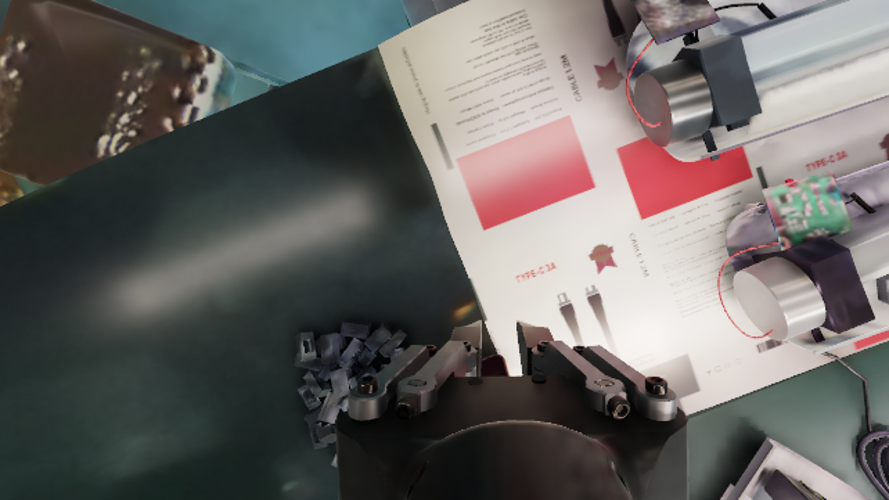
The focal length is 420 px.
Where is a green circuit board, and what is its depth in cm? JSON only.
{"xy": [801, 222], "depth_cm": 27.9}
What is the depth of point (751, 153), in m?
0.315
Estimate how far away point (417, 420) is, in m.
0.112
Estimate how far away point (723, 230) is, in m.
0.319
